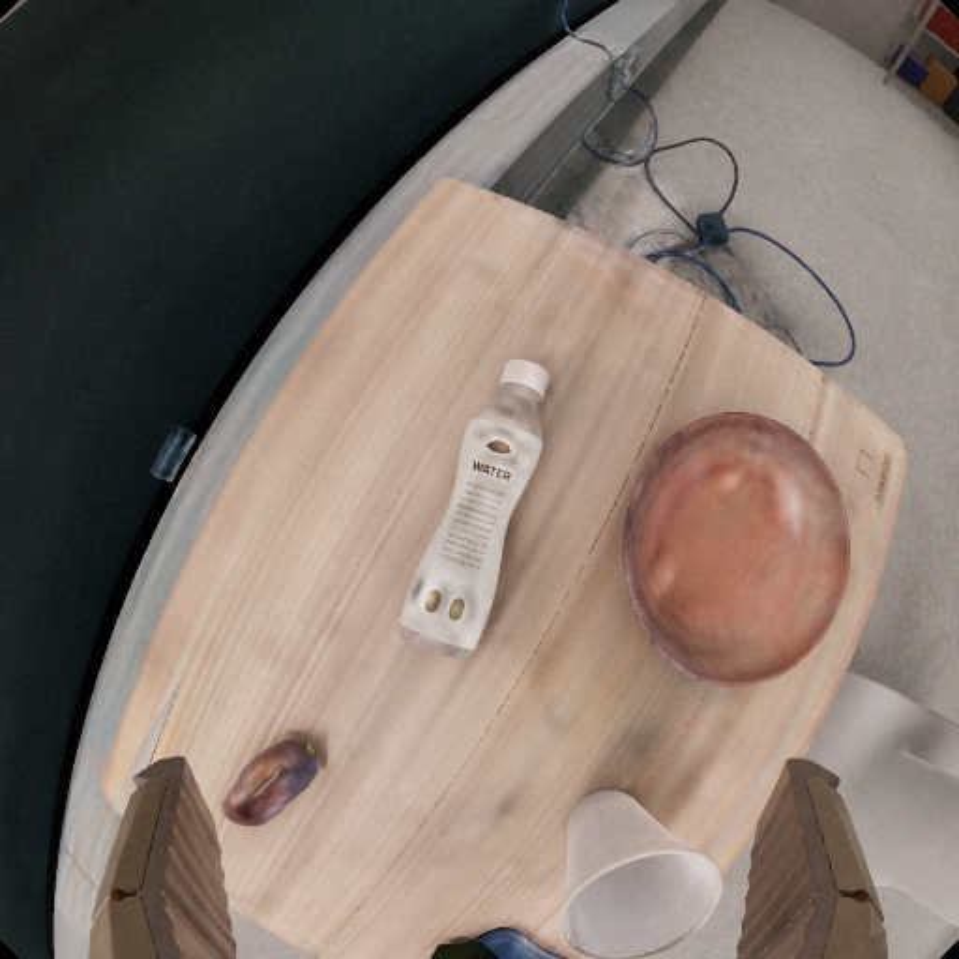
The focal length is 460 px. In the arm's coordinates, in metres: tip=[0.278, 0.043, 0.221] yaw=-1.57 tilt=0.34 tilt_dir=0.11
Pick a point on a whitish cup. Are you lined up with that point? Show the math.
Whitish cup: at (628, 894)
Going straight down, the gripper lands at: (494, 641)
Offset right in the image: about 0.103 m
Offset up in the image: about -0.201 m
Image right, in the arm's axes = (cos(yaw), sin(yaw)) = (cos(-1.57), sin(-1.57)) = (0.001, -1.000)
Image up, in the arm's axes = (-sin(yaw), cos(yaw)) = (1.000, 0.001)
Move = offset right * image right + offset up * image up = 0.103 * (0.001, -1.000) + (-0.201) * (1.000, 0.001) = (-0.201, -0.103) m
Target = tip + move = (0.278, 0.043) + (-0.201, -0.103) = (0.077, -0.060) m
Length of the move = sqrt((-0.201)^2 + (-0.103)^2) = 0.226 m
Lined up (within 0.02 m)? 0.226 >= 0.02, so no
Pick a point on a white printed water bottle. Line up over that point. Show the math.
White printed water bottle: at (471, 517)
Going straight down, the gripper lands at: (494, 641)
Offset right in the image: about -0.015 m
Offset up in the image: about 0.091 m
Image right, in the arm's axes = (cos(yaw), sin(yaw)) = (cos(-1.57), sin(-1.57)) = (0.001, -1.000)
Image up, in the arm's axes = (-sin(yaw), cos(yaw)) = (1.000, 0.001)
Move = offset right * image right + offset up * image up = -0.015 * (0.001, -1.000) + 0.091 * (1.000, 0.001) = (0.091, 0.015) m
Target = tip + move = (0.278, 0.043) + (0.091, 0.015) = (0.369, 0.058) m
Length of the move = sqrt(0.091^2 + 0.015^2) = 0.092 m
Lined up before moving (within 0.02 m)? 0.092 >= 0.02, so no
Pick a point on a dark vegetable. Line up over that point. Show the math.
Dark vegetable: at (274, 793)
Going straight down, the gripper lands at: (494, 641)
Offset right in the image: about -0.171 m
Offset up in the image: about -0.132 m
Image right, in the arm's axes = (cos(yaw), sin(yaw)) = (cos(-1.57), sin(-1.57)) = (0.001, -1.000)
Image up, in the arm's axes = (-sin(yaw), cos(yaw)) = (1.000, 0.001)
Move = offset right * image right + offset up * image up = -0.171 * (0.001, -1.000) + (-0.132) * (1.000, 0.001) = (-0.132, 0.171) m
Target = tip + move = (0.278, 0.043) + (-0.132, 0.171) = (0.146, 0.214) m
Length of the move = sqrt((-0.132)^2 + 0.171^2) = 0.216 m
Lined up before moving (within 0.02 m)? 0.216 >= 0.02, so no
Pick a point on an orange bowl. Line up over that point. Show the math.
Orange bowl: at (742, 525)
Going straight down, the gripper lands at: (494, 641)
Offset right in the image: about 0.207 m
Offset up in the image: about 0.086 m
Image right, in the arm's axes = (cos(yaw), sin(yaw)) = (cos(-1.57), sin(-1.57)) = (0.001, -1.000)
Image up, in the arm's axes = (-sin(yaw), cos(yaw)) = (1.000, 0.001)
Move = offset right * image right + offset up * image up = 0.207 * (0.001, -1.000) + 0.086 * (1.000, 0.001) = (0.086, -0.207) m
Target = tip + move = (0.278, 0.043) + (0.086, -0.207) = (0.364, -0.164) m
Length of the move = sqrt(0.086^2 + (-0.207)^2) = 0.224 m
Lined up before moving (within 0.02 m)? 0.224 >= 0.02, so no
